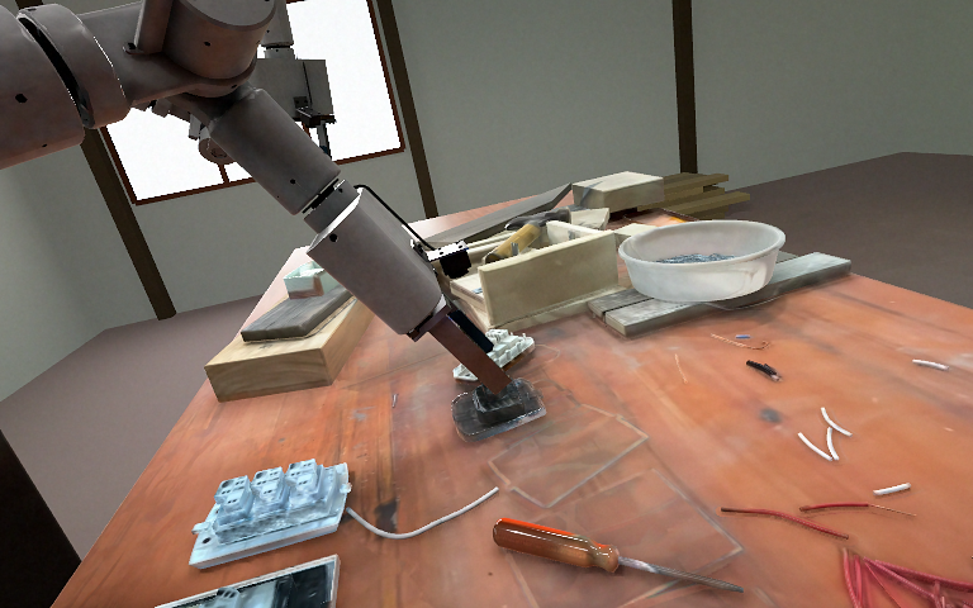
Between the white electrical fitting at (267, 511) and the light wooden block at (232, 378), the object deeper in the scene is the light wooden block.
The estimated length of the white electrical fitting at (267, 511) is 12.2 cm.
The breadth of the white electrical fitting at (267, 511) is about 6.3 cm.
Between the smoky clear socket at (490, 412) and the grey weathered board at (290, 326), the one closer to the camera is the smoky clear socket.
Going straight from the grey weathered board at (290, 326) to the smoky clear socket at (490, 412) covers 30.1 cm.
